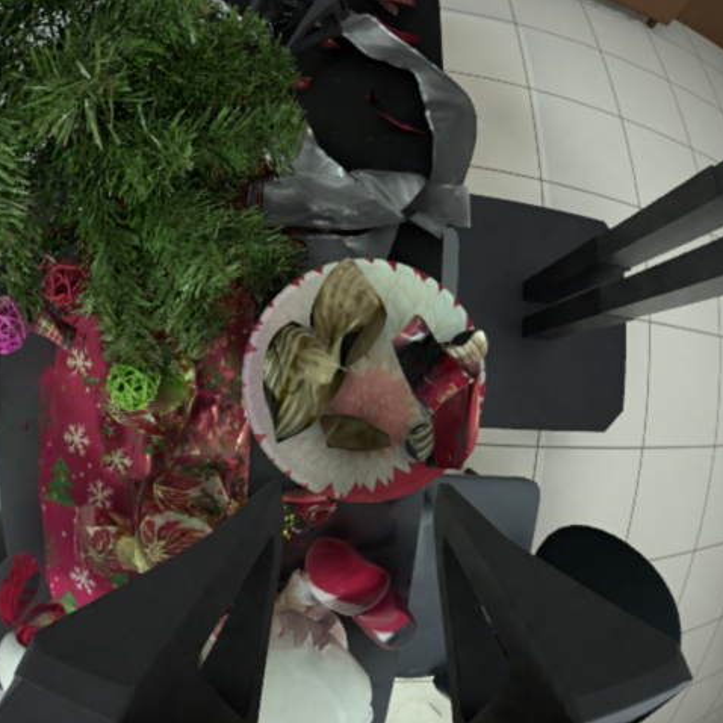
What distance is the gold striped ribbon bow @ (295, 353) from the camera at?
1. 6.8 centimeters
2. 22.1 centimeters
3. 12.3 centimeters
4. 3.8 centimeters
2. 22.1 centimeters
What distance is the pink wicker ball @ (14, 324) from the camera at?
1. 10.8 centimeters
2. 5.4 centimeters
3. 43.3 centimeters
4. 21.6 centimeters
4. 21.6 centimeters
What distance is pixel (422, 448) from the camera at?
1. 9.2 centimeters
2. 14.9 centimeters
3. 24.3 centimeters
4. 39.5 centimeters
3. 24.3 centimeters
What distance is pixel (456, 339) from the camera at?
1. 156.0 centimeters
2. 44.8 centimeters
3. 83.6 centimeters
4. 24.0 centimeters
4. 24.0 centimeters
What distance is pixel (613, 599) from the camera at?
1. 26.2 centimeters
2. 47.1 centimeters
2. 47.1 centimeters
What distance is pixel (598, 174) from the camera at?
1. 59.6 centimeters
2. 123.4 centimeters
2. 123.4 centimeters
